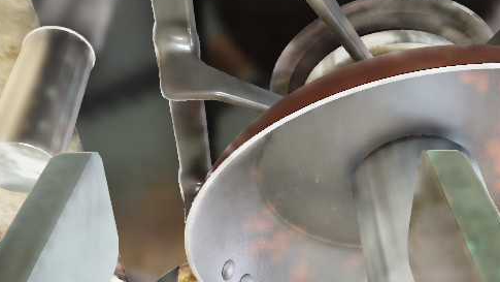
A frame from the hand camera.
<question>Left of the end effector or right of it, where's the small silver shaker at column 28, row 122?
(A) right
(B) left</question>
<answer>B</answer>
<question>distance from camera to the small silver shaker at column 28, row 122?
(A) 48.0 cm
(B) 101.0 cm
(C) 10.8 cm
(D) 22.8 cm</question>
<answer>D</answer>
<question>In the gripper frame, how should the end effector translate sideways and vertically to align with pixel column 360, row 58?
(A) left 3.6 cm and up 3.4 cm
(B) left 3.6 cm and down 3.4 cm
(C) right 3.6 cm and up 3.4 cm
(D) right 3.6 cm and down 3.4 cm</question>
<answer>D</answer>
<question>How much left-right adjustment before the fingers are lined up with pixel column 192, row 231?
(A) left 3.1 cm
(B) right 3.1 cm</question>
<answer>A</answer>
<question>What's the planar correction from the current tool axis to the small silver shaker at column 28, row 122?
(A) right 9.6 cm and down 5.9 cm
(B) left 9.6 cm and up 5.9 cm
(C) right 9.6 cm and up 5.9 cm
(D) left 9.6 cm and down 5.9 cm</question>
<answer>D</answer>
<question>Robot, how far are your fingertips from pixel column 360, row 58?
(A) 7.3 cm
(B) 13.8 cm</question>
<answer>B</answer>
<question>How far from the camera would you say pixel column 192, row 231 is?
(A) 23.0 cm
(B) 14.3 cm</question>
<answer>A</answer>
